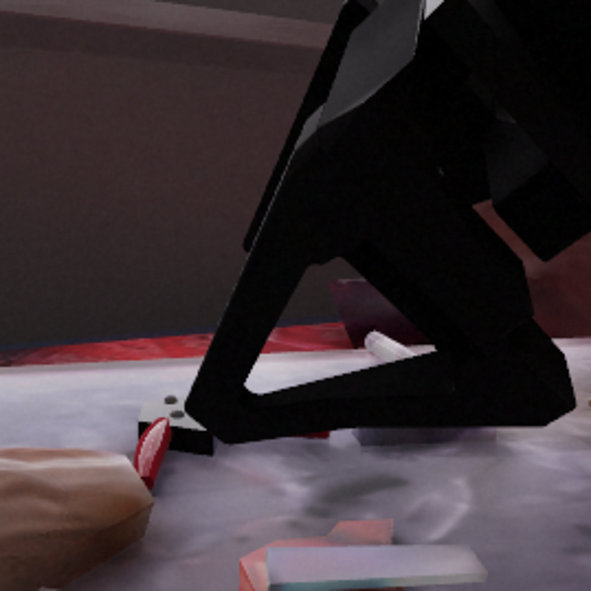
Q: Find the distance between the spot at pixel (x=532, y=420) and the camera. Tell me briefly.
A: Estimated at 5.4 in.
Q: How much distance separates the camera from the spot at pixel (x=431, y=60)? Answer in a sentence.
A: It's roughly 5.3 in from the lens.
Q: camera to the spot at pixel (x=297, y=183) distance pls
Tell me briefly.
A: 4.7 in or so.
Q: Say the depth of the spot at pixel (x=212, y=429). Tell me briefly.
A: 6.9 in or so.
Q: what depth is the spot at pixel (x=77, y=559) at
Tell me briefly.
A: Roughly 9.1 in.
Q: i need the depth for the spot at pixel (x=273, y=556)
Tell me briefly.
A: About 8.3 in.
Q: How far into the scene is the spot at pixel (x=578, y=18), counting from the camera? Tell me briefly.
A: Close to 5.2 in.
